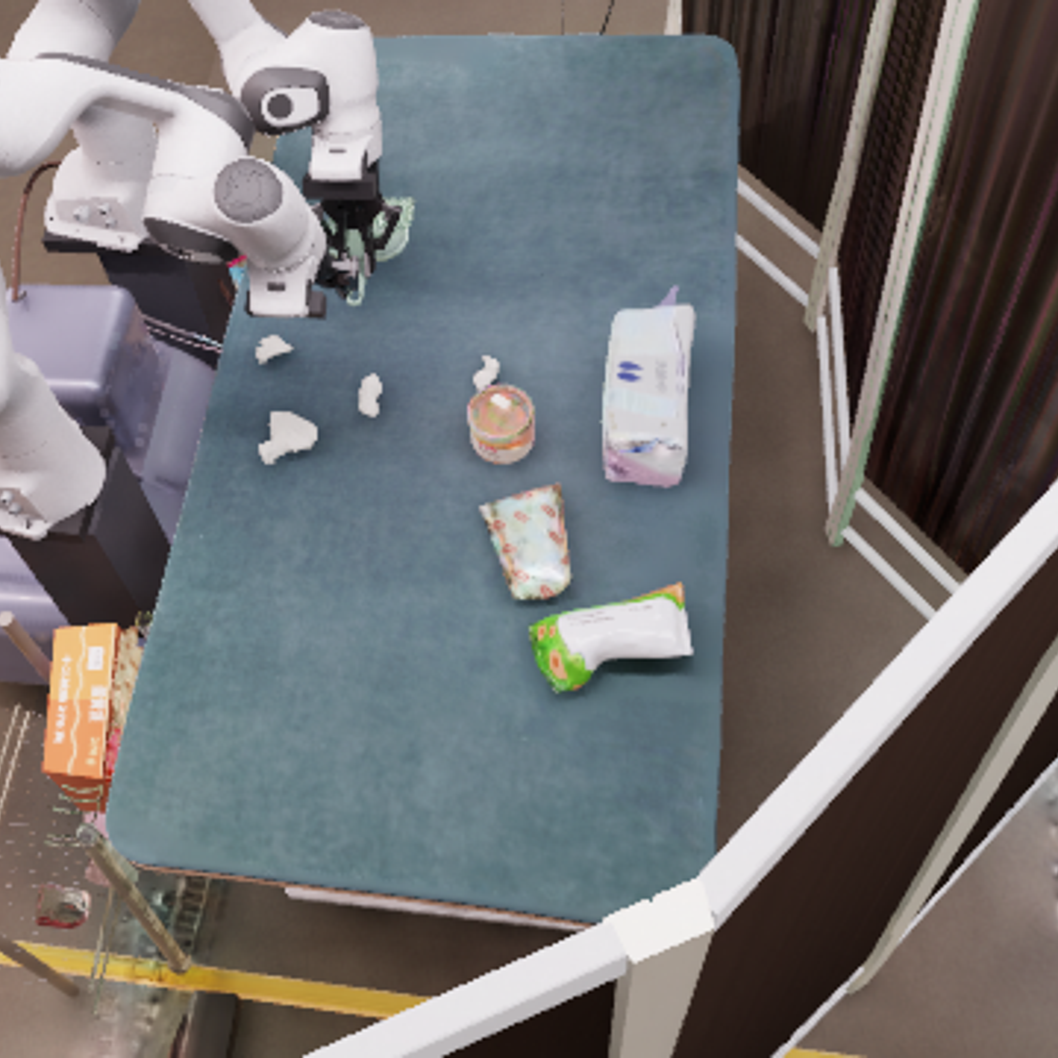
How about the packet located at (536, 565), does it exceed 0.2 metres across? -> no
How far does the camera sit from the brownish rod located at (124, 880)? No need to be exact. Reply in plain English. -> The distance from the camera to the brownish rod located at (124, 880) comes out to 1.9 metres.
How long would a straight line from the brownish rod located at (124, 880) to the bag located at (562, 645) be? No need to be exact. Reply in plain English. -> The vector from the brownish rod located at (124, 880) to the bag located at (562, 645) has a length of 0.7 metres.
